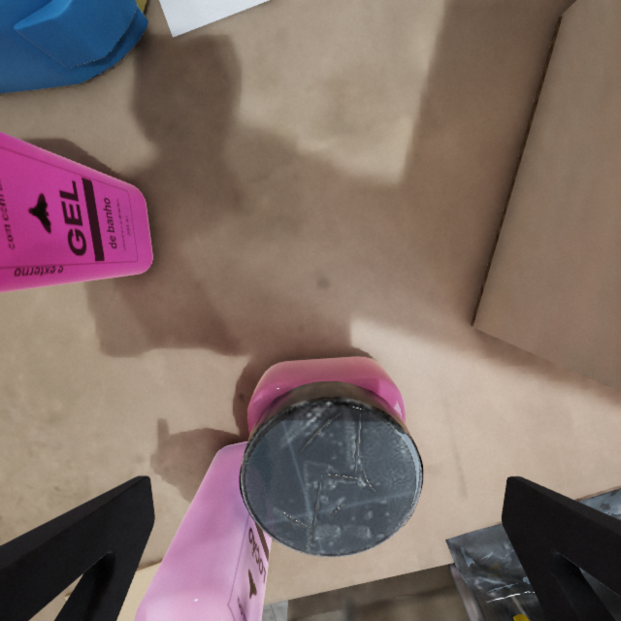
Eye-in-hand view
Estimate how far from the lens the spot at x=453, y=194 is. 18.0 cm
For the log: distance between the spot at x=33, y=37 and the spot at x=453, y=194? 22.3 cm
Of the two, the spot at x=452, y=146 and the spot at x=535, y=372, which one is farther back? the spot at x=535, y=372
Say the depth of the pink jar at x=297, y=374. 17.1 cm
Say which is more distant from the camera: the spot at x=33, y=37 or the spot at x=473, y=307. the spot at x=473, y=307
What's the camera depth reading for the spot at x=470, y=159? 17.6 cm
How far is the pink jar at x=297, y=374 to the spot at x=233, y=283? 7.2 cm
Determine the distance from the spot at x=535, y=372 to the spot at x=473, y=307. 6.5 cm
